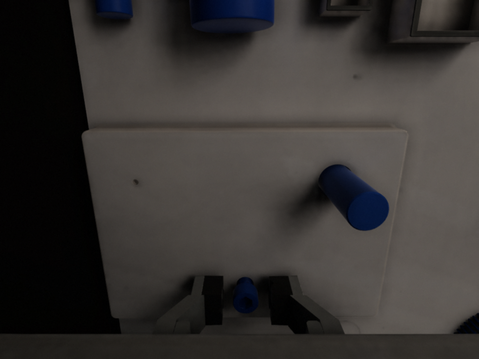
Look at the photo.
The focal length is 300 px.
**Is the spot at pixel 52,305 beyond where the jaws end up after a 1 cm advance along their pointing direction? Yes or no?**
Yes

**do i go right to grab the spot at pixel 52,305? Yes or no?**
No

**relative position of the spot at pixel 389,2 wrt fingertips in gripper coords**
Right: 6.3 cm; up: 13.7 cm; forward: 1.5 cm

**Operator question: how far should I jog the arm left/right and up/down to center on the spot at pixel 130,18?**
Left: 5.2 cm; up: 13.0 cm

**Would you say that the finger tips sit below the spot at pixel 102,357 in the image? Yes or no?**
No

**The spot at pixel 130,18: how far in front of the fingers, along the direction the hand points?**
1.5 cm

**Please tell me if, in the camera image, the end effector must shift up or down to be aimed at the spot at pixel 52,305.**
Down

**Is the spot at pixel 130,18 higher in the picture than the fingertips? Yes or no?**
Yes

